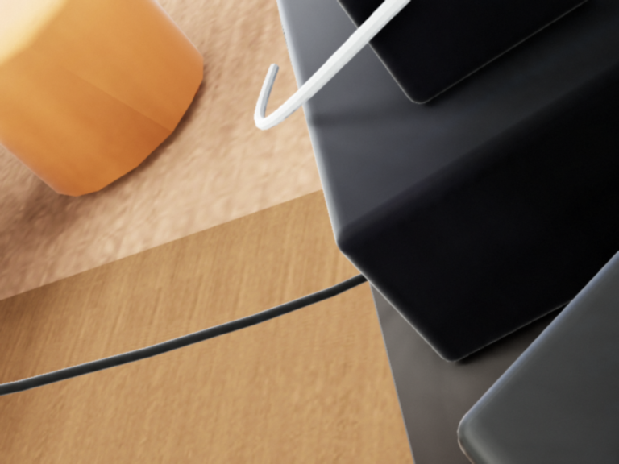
Query: Estimate the distance between the camera and the surface at x=450, y=134. A rough figure will do. Spell it out.
Result: Twenty-seven centimetres.
Query: Taking depth into account, what's the distance between the surface at x=450, y=134 and the surface at x=580, y=25? A rough figure will do. Spell it out.
Result: Five centimetres.
Query: If I'm looking through this camera, how far away is the surface at x=327, y=132? A rough figure will do. Spell it out.
Result: Thirty centimetres.
